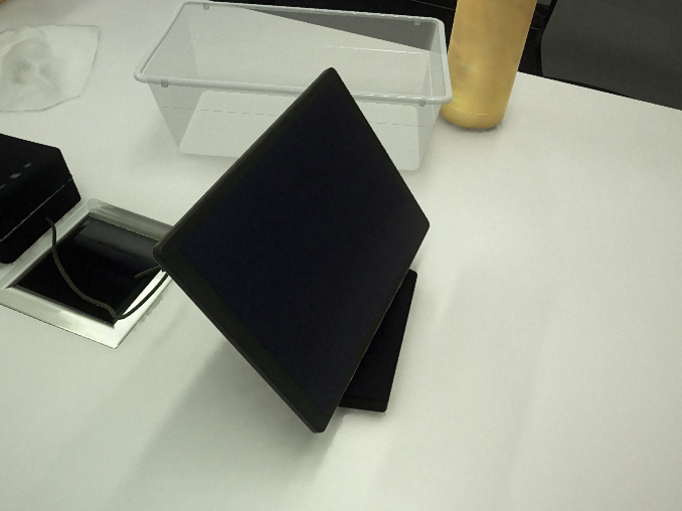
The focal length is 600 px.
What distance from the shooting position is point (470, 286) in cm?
60.7

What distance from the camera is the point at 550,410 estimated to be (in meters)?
0.51

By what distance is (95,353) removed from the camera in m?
0.53

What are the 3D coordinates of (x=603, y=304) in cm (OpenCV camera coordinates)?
(26.2, 4.9, 59.8)

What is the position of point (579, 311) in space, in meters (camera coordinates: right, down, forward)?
(0.235, 0.055, 0.590)

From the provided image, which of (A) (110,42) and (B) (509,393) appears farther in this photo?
(A) (110,42)

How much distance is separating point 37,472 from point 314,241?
272 millimetres

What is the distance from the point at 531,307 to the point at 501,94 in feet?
1.02

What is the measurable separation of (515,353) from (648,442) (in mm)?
128

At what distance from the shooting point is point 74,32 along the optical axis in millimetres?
927

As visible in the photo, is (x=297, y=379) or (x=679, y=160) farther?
(x=679, y=160)

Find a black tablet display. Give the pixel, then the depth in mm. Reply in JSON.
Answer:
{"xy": [263, 275], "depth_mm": 418}

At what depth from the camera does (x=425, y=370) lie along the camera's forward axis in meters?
0.53

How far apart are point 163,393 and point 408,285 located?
242 mm

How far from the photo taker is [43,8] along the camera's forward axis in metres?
0.99

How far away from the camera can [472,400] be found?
20.25 inches

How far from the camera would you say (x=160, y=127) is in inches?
30.57

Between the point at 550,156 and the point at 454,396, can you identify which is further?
the point at 550,156
